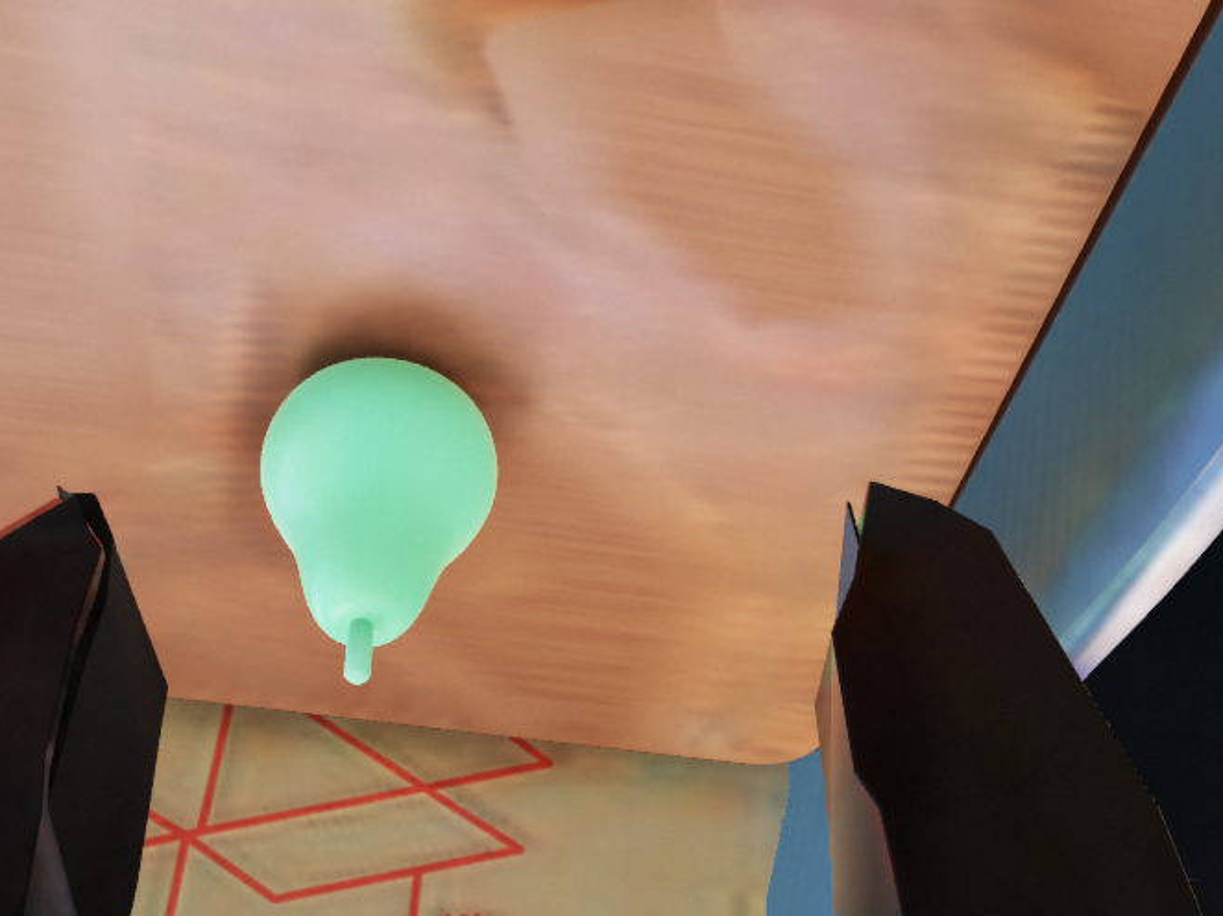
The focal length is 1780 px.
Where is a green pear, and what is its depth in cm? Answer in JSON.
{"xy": [388, 451], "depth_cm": 29.3}
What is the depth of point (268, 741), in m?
0.392
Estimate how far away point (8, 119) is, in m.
0.279
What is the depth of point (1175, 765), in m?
0.853
